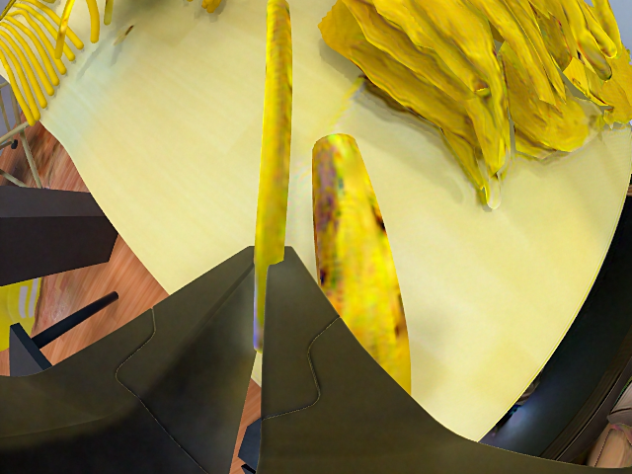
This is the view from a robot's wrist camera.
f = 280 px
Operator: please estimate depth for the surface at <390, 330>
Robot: 81mm
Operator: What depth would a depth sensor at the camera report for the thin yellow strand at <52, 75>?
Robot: 137mm
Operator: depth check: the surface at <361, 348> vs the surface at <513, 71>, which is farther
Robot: the surface at <513, 71>
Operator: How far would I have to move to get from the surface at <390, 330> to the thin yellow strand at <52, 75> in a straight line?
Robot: 298mm
